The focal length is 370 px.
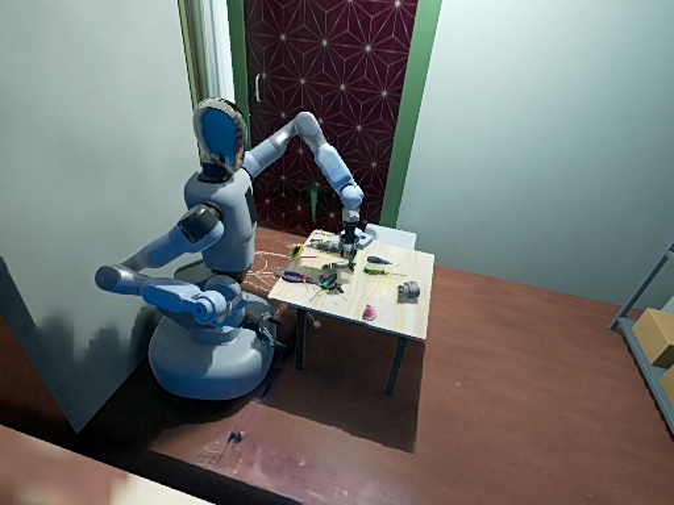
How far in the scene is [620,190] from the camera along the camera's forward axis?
84.95 inches

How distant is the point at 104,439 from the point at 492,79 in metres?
2.574

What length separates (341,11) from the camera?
2.015m

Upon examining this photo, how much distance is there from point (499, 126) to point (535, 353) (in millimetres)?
1332

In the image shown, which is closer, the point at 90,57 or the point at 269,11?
the point at 90,57

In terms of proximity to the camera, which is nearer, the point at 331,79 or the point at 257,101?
the point at 331,79

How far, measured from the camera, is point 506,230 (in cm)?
248.2

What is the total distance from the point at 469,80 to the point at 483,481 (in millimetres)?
1992

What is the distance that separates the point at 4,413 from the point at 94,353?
51.2 cm

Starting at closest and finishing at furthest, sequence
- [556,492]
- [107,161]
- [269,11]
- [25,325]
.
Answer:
[25,325] → [107,161] → [556,492] → [269,11]

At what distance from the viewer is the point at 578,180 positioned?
219.2 centimetres

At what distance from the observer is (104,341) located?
1.599m

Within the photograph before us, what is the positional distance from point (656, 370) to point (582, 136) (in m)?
1.318

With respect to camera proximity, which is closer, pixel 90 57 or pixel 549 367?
pixel 90 57

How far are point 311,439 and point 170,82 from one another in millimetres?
1703

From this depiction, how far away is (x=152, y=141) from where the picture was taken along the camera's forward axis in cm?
160.8

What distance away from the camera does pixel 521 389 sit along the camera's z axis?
1.927 metres

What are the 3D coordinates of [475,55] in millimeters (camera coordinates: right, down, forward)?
(749, -1061, 1988)

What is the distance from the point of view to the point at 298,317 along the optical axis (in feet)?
5.560

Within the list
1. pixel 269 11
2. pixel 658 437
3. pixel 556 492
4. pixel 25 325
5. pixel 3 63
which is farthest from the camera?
pixel 269 11

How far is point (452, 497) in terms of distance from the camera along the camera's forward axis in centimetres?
148.3

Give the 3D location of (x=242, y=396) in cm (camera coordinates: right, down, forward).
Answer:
(-45.1, 69.1, 176.7)

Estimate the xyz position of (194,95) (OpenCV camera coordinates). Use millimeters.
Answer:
(-701, -772, 1810)
